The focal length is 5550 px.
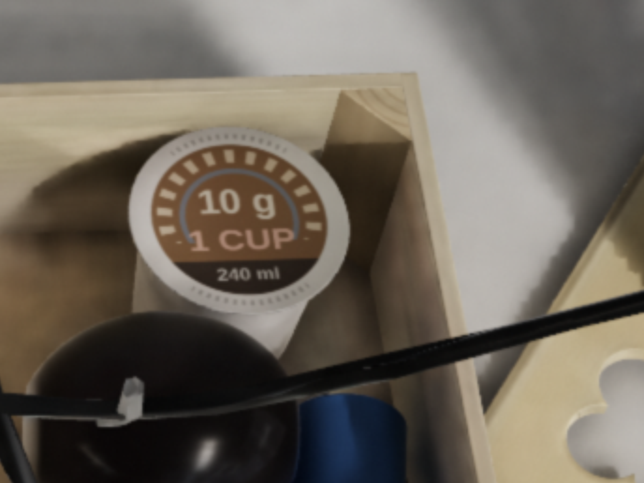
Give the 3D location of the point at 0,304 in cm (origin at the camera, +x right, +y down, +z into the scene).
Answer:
(-7.4, 1.5, 128.6)

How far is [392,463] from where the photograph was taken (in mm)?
1251

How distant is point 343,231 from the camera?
1.259 metres

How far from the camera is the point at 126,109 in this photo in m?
1.258

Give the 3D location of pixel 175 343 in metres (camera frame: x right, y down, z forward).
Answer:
(-0.032, 0.023, 1.225)

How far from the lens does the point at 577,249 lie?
4.348ft

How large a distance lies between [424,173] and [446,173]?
0.252 ft

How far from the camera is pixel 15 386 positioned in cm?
127.4

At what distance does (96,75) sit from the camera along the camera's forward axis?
52.36 inches

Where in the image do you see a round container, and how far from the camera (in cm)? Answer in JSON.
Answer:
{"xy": [197, 236], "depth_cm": 125.2}

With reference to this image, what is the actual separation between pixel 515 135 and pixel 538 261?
36 millimetres

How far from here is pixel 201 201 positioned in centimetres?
125.7

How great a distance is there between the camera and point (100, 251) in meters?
1.298

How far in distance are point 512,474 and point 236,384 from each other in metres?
0.088

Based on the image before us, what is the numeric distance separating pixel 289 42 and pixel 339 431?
0.132 meters
